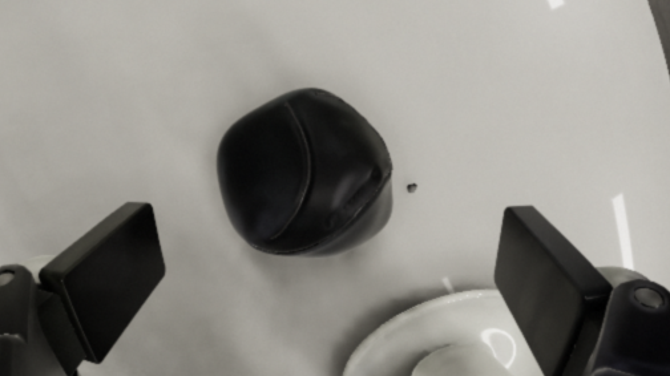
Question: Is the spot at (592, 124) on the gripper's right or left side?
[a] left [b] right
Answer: [b]

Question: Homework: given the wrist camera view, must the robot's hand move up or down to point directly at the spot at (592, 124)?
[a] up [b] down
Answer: [a]

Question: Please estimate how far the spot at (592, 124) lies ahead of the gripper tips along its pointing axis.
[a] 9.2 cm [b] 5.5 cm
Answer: [b]

